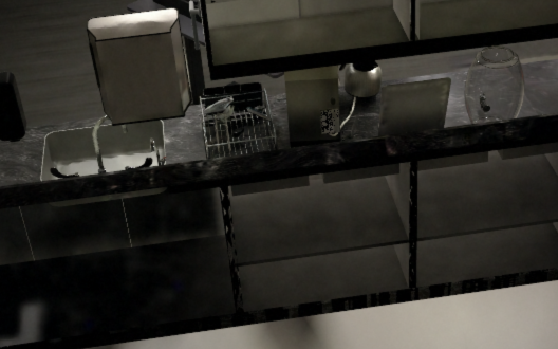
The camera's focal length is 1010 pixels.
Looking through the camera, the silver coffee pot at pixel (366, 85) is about 444 cm away.
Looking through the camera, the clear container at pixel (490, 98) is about 407 cm away.
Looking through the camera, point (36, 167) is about 428 cm away.
